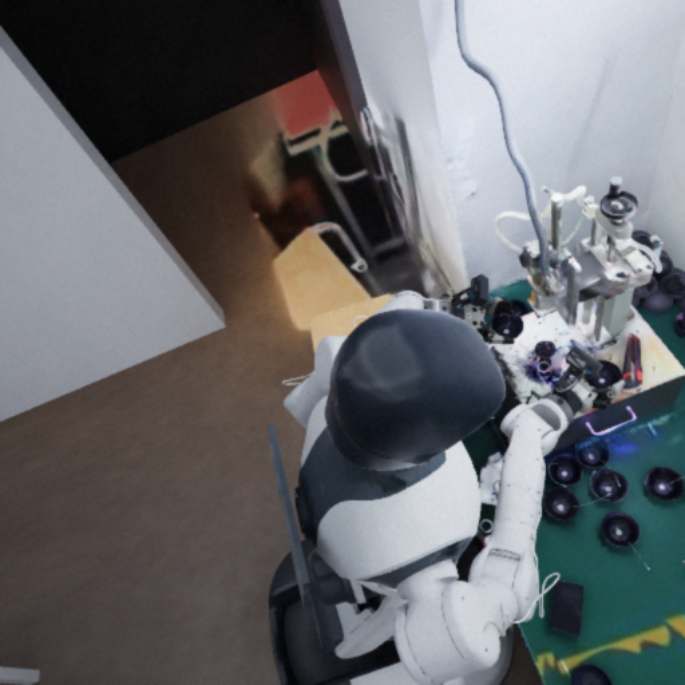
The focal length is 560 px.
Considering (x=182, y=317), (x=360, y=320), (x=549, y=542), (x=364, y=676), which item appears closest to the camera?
(x=549, y=542)

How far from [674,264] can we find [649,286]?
0.206 m

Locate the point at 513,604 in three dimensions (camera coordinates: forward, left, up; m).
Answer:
(0.947, -0.289, -0.444)

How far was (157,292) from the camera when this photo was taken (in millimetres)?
2648

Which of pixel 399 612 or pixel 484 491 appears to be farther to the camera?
pixel 484 491

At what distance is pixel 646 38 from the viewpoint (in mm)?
1198

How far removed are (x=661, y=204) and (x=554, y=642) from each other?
1.182 m

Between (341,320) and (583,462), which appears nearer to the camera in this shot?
(583,462)

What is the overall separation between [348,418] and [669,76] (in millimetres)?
1214

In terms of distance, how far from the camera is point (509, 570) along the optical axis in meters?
1.014

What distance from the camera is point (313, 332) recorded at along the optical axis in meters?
2.131

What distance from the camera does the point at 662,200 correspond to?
155.3 cm

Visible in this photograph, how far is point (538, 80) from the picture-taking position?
1207 millimetres

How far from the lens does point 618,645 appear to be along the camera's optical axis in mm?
1146

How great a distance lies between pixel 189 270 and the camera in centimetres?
271.5

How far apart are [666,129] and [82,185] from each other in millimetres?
1956

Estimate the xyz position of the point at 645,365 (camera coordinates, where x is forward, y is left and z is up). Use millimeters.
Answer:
(1277, -693, -54)
